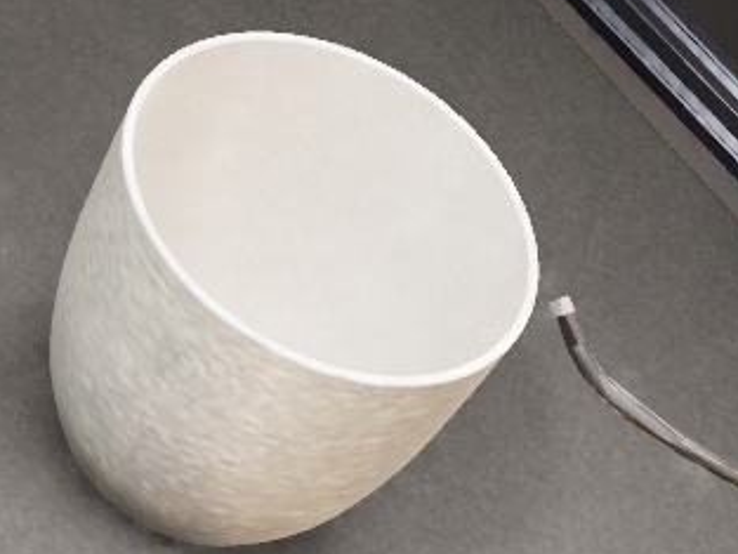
the spot at pixel (661, 343) depth	1127 mm
distance camera to the spot at pixel (475, 361)	922 mm
the spot at pixel (692, 78) distance from the deep round container at (343, 317)	221 mm
the deep round container at (343, 317) distance to camera	1026 mm
d_depth(the spot at pixel (692, 78), the spot at pixel (69, 364))	242 mm
line length the spot at pixel (661, 343) to the spot at pixel (69, 364)	249 mm
the spot at pixel (369, 333) z distance from camera	1021 mm
the spot at pixel (218, 208) depth	1017 mm
